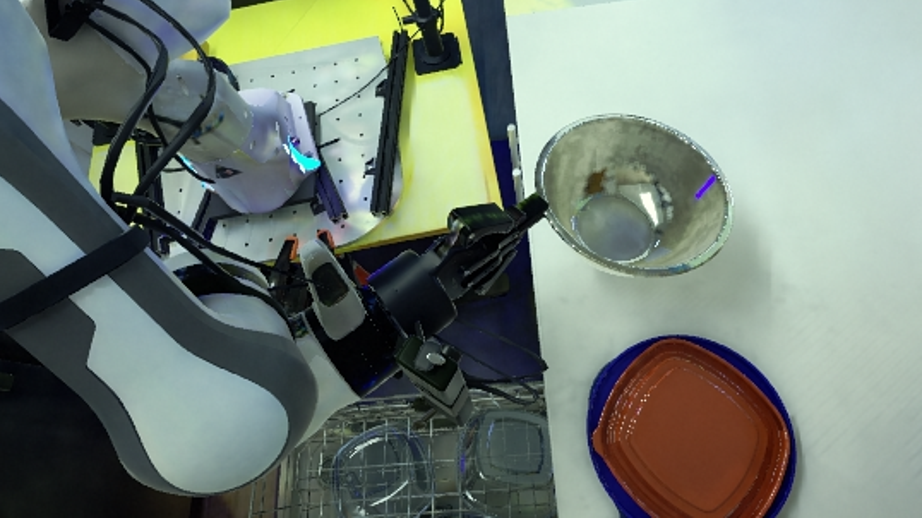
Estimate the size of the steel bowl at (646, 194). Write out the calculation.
True span ≈ 18.4 cm
Opposite edges: (541, 195), (731, 195)
Apparent span = 731 − 541 = 190 px
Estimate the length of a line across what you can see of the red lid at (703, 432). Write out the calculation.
True span ≈ 16.4 cm
Opposite edges: (635, 501), (753, 383)
Apparent span = √((753 − 635)² + (501 − 383)²) = 167 px
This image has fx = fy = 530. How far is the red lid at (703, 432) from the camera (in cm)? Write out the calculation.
Distance = focal length × true span ÷ apparent span = 530 × 16.4 ÷ 167 = 52.0 cm
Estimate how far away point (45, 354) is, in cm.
23.7
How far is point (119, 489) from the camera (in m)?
1.133
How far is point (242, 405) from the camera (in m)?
0.275
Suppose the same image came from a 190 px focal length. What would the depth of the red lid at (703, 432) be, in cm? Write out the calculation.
Distance = focal length × true span ÷ apparent span = 190 × 16.4 ÷ 167 = 18.7 cm
